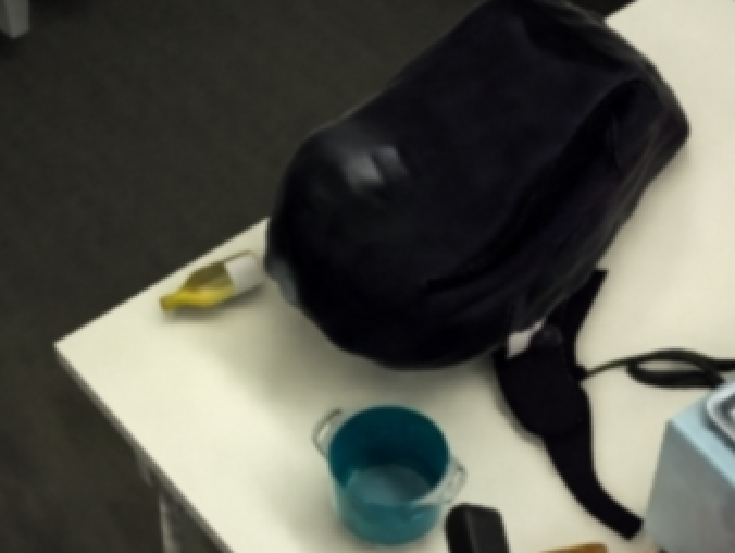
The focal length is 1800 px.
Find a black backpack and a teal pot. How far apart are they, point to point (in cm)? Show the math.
Black backpack: pixel (490, 173), depth ≈ 174.6 cm
Teal pot: pixel (407, 449), depth ≈ 174.4 cm
Gap across the image ≈ 27.9 cm
Depth gap = 174.6 - 174.4 = 0.2 cm
Distance = sqrt(gap across the image^2 + depth gap^2) = sqrt(27.9^2 + 0.2^2) = 27.9 cm
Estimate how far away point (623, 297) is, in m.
1.872
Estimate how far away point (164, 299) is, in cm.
186.0
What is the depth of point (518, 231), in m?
1.717
